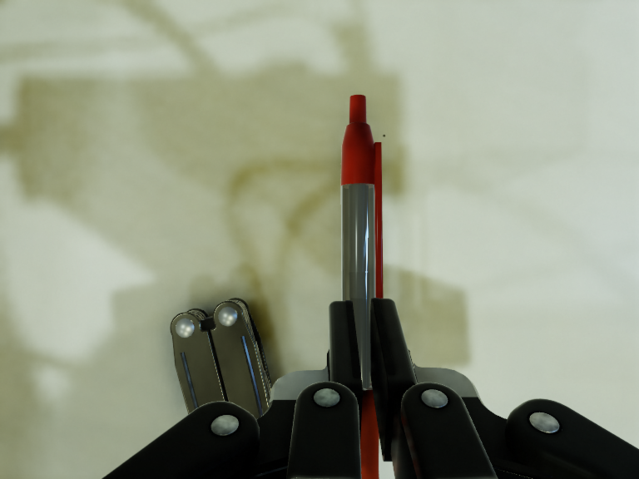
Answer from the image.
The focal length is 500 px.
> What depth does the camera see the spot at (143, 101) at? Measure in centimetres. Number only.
19
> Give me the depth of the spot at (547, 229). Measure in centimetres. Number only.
19
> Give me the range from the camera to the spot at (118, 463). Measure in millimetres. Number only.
189
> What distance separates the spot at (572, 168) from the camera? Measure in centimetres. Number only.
19
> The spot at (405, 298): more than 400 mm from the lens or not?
Nope
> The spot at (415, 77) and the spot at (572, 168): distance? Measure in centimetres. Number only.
7
